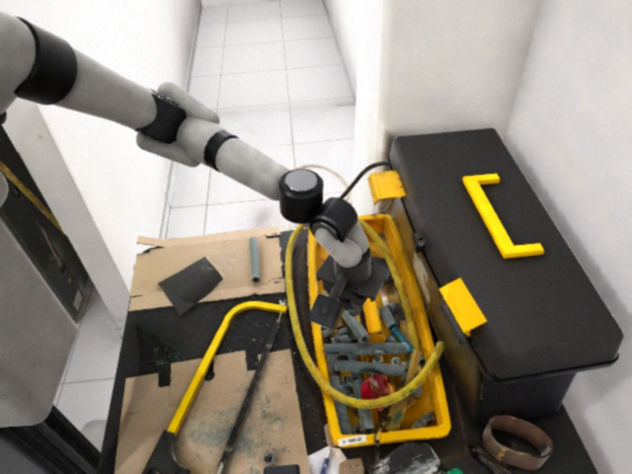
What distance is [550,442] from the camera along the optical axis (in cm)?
71.7

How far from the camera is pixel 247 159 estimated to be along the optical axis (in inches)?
28.27

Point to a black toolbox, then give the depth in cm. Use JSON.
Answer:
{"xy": [520, 305], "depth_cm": 66.0}

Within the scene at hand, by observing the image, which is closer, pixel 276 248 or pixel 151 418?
pixel 151 418

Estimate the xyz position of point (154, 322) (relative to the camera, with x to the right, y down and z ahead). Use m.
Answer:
(-0.323, 0.171, 0.964)

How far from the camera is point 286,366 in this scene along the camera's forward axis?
34.58 inches

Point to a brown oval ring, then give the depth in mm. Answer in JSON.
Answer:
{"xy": [509, 423], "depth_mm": 759}

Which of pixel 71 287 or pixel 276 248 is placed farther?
pixel 71 287

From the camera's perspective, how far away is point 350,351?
0.839m

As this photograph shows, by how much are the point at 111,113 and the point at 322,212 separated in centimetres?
33.3

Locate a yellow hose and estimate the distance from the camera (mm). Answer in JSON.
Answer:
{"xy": [355, 401], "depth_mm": 765}

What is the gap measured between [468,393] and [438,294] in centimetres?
16.6

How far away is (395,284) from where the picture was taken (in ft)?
3.154

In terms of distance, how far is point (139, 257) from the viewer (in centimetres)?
108.7

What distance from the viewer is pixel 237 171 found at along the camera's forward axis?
72.5cm

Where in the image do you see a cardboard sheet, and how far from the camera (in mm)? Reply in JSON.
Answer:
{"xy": [160, 263], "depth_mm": 1072}

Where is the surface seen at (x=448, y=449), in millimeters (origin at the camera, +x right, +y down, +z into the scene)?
(211, 338, 765)

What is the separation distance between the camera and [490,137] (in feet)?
3.068

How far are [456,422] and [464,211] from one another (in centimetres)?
34.7

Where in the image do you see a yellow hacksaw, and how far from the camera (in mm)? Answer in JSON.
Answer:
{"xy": [166, 463], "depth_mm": 747}

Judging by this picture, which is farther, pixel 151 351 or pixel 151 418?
pixel 151 351

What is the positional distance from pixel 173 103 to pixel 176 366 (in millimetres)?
470
